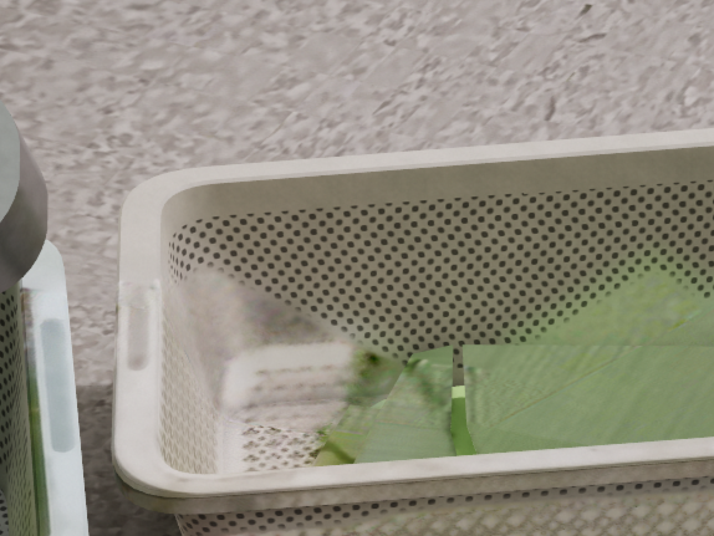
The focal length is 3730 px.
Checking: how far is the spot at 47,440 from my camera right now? 2.13 metres
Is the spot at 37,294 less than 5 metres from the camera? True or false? true
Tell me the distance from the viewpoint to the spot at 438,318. 2.41 metres
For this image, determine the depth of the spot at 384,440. 2.32 metres
